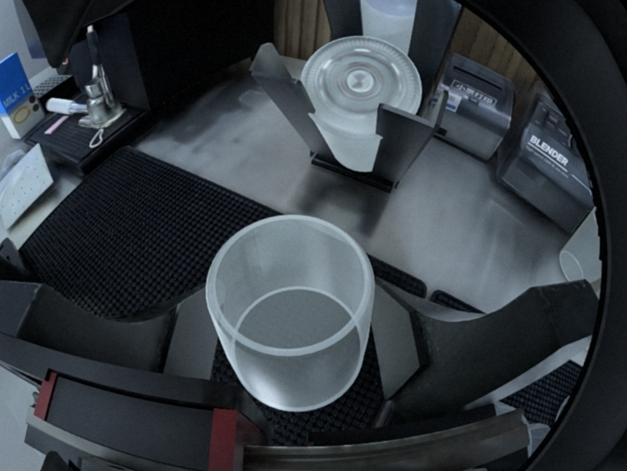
Along the viewing direction, how far away is the white perforated board at pixel (16, 203) in mm? Just the number. 255
What is the distance between the camera and the clear cup at pixel (294, 275) in mm? Just the number. 106
The black cup holder at pixel (431, 38) vs the blue white carton at pixel (8, 99), which is nearer the lens? black cup holder
